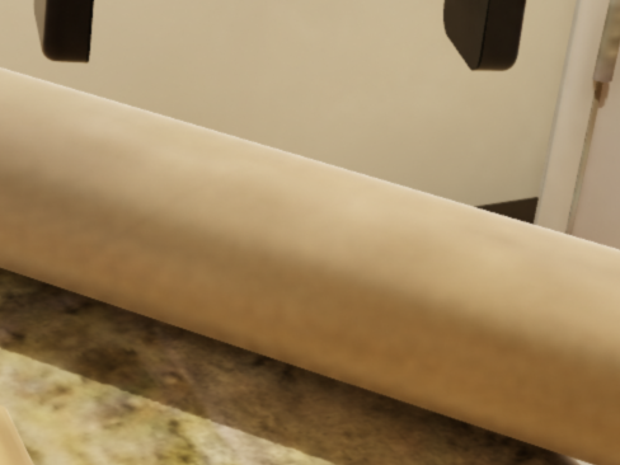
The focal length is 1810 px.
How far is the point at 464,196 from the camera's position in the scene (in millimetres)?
2170

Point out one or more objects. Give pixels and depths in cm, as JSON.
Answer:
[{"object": "brown cylinder", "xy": [391, 276], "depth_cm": 38.0}]

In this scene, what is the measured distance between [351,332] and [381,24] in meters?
1.626

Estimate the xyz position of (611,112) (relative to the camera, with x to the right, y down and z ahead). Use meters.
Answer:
(0.368, -0.146, 2.203)

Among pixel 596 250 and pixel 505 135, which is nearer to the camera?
pixel 596 250

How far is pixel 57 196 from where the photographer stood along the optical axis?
0.404 m

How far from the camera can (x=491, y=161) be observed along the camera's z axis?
7.102 ft

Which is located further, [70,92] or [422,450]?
[70,92]

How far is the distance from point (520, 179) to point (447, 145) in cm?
13.1

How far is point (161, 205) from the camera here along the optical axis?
39.6cm

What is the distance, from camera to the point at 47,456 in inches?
14.68

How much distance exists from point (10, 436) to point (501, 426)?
0.104 meters

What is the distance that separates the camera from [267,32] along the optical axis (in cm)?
192.1

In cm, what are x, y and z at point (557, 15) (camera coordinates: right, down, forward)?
(28.8, -25.2, 210.6)

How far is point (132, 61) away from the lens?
1858mm

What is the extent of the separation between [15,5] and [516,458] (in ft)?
4.715

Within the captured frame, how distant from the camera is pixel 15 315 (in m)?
0.420
